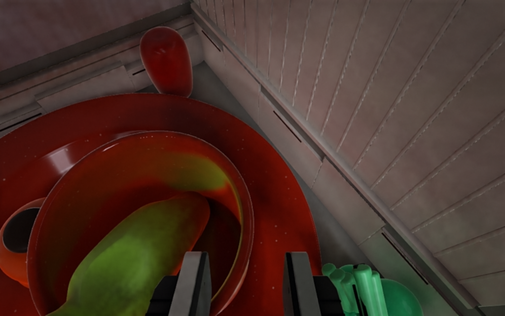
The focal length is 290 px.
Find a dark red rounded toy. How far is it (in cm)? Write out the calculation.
Pixel: (170, 64)
Opposite edges: (145, 69), (190, 57)
Span in pixels = sqrt((190 - 145)^2 + (69 - 57)^2) = 47 px
Physical span: about 3.6 cm
Depth = focal length * physical span / span in pixels = 290 * 3.6 / 47 = 22.2 cm
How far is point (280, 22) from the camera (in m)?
0.147
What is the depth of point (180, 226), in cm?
13.0
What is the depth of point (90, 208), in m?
0.140
